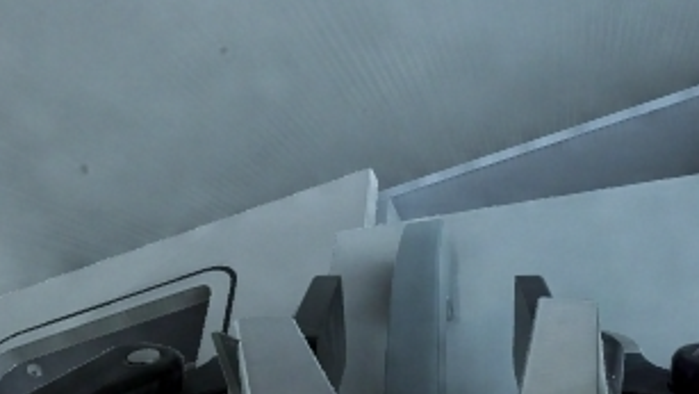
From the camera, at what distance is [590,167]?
36.4 centimetres

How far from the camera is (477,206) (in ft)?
1.244

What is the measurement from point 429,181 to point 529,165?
0.156 ft

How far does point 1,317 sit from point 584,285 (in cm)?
31.0

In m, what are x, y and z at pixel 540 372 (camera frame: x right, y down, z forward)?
(0.025, 0.022, 0.102)

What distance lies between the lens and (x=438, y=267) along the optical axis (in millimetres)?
196

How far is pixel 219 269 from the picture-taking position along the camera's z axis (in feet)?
1.191

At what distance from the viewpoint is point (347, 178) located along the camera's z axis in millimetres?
384

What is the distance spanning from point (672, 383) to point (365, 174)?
0.264 meters

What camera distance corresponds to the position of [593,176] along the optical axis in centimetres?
36.6

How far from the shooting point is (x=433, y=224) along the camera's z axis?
225 millimetres

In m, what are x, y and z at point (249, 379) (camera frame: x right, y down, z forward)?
(-0.012, 0.022, 0.099)

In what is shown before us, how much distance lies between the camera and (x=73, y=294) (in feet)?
1.326

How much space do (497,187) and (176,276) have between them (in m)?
0.152

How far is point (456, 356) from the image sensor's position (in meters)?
0.206

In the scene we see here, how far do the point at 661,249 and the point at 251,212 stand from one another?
0.222 meters

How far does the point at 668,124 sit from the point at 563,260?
15.5 cm

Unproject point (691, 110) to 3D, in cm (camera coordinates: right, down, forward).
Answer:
(15.2, -3.8, 34.5)
